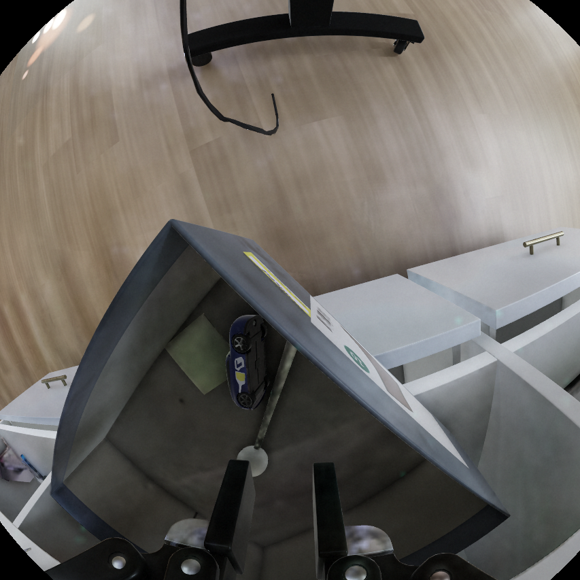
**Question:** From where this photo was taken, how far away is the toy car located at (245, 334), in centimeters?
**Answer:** I'd say 15.9 cm.

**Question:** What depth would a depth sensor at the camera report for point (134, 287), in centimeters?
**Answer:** 7.9 cm from the camera.

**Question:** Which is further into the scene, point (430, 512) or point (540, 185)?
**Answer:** Point (540, 185) is deeper.

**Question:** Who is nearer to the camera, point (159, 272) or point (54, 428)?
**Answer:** That's point (159, 272).

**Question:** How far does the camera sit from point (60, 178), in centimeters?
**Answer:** Its depth is about 53.1 cm.

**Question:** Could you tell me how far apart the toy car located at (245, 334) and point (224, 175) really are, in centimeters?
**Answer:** roughly 48.8 cm

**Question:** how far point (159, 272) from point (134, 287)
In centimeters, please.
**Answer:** Approximately 1.2 cm.

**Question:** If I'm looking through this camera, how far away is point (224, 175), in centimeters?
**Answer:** The depth is 53.4 cm.

